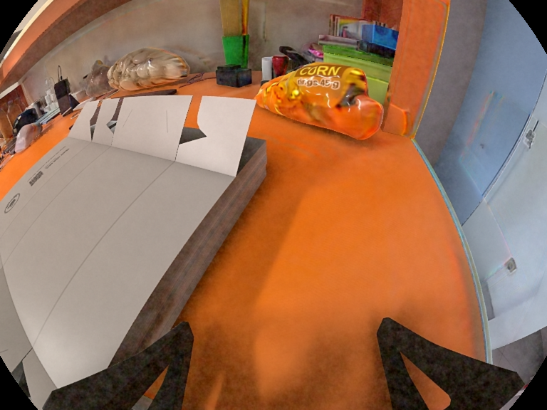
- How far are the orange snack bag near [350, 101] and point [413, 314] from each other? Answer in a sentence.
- They're about 8.3 inches apart.
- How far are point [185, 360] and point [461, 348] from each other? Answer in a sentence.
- They're about 7.0 inches apart.
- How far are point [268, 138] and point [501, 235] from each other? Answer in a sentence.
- They're about 58.5 inches apart.
